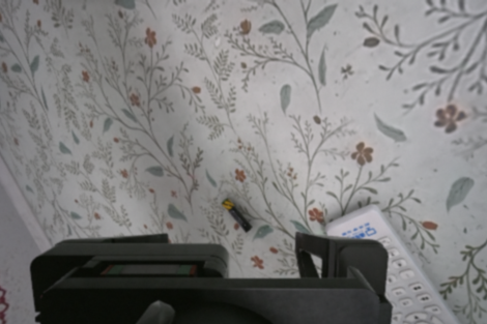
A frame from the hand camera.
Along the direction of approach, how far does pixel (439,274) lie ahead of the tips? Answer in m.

Around 0.034 m.

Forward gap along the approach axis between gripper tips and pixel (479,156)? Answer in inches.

Around 0.6 in.

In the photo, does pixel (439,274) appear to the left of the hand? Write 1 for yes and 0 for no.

0

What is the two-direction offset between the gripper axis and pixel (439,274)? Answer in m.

0.173 m to the right and 0.042 m down.

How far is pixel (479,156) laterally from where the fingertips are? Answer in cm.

17.8 cm to the right.

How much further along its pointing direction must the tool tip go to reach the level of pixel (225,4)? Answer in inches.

Around 3.4 in.

